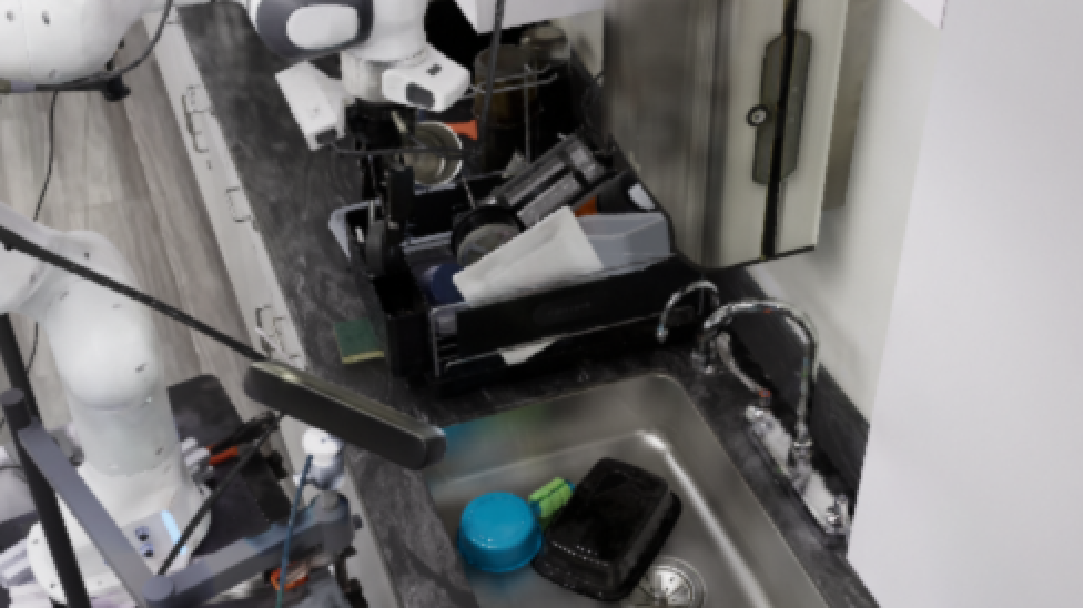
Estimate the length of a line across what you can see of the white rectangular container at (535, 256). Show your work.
True size ≈ 17.2 cm
Opposite edges: (475, 299), (585, 236)
Apparent size = √((585 − 475)² + (299 − 236)²) = 127 px
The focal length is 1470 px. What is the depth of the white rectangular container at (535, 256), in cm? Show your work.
Distance from the camera = focal length × true size ÷ apparent size = 1470 × 17.2 ÷ 127 = 199.1 cm
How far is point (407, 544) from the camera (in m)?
1.85
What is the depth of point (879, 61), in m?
1.61
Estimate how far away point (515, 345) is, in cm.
203.7
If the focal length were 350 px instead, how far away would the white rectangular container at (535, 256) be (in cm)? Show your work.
Distance from the camera = focal length × true size ÷ apparent size = 350 × 17.2 ÷ 127 = 47.4 cm
